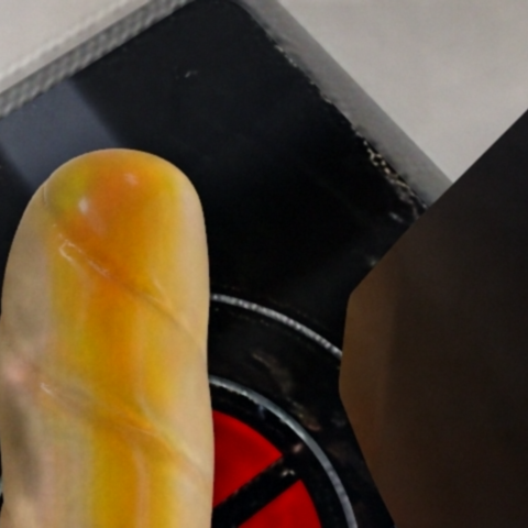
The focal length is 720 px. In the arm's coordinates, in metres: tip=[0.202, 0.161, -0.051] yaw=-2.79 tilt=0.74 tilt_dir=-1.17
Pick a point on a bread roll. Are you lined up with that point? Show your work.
Bread roll: pixel (94, 364)
Going straight down, the gripper lands at: (107, 378)
Gap right in the image ~ -0.002 m
Gap up in the image ~ 0.002 m
Image right, in the arm's axes = (cos(yaw), sin(yaw)) = (cos(-2.79), sin(-2.79)) = (-0.939, -0.344)
Image up, in the arm's axes = (-sin(yaw), cos(yaw)) = (0.344, -0.939)
Move = gap right * image right + gap up * image up = -0.002 * (-0.939, -0.344) + 0.002 * (0.344, -0.939) = (0.003, -0.001) m
Goal = tip + move = (0.202, 0.161) + (0.003, -0.001) = (0.205, 0.160) m
Distance to move = sqrt(0.003**2 + (-0.001)**2) = 0.003 m
Lined up (within 0.02 m)? 0.003 < 0.02, so yes
